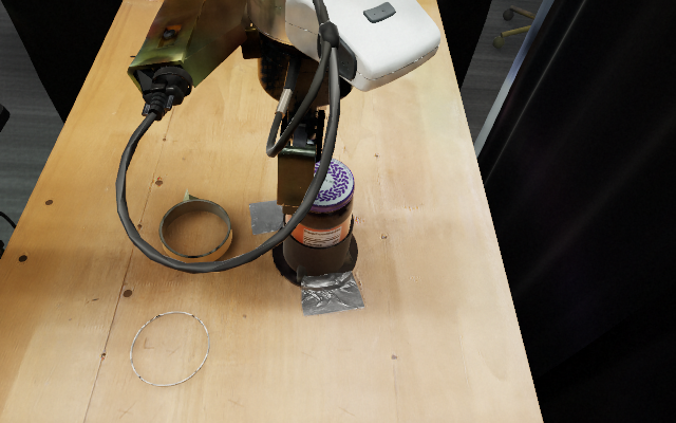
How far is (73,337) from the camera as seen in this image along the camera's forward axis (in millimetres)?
483

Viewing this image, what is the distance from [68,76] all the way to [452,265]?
999 millimetres

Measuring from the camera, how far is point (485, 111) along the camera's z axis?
6.746 feet

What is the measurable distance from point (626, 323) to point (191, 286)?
75.4cm

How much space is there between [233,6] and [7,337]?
0.418 meters

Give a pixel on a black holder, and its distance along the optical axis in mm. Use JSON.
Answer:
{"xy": [345, 254], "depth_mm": 539}

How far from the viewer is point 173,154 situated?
2.097 feet

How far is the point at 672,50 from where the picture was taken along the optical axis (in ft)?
2.052

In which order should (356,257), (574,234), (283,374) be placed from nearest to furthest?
(283,374), (356,257), (574,234)

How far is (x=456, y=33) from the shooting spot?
3.685 ft

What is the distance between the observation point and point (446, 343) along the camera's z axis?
1.687 ft

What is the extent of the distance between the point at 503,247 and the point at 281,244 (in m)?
0.755

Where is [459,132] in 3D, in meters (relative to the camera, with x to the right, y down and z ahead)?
(0.188, -0.121, 0.713)

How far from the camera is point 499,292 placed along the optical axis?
0.557 m

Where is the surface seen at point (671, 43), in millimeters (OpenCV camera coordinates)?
(452, -227, 628)

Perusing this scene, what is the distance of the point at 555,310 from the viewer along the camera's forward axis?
0.863 meters

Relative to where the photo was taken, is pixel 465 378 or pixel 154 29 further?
pixel 465 378

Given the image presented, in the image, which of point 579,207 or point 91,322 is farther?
point 579,207
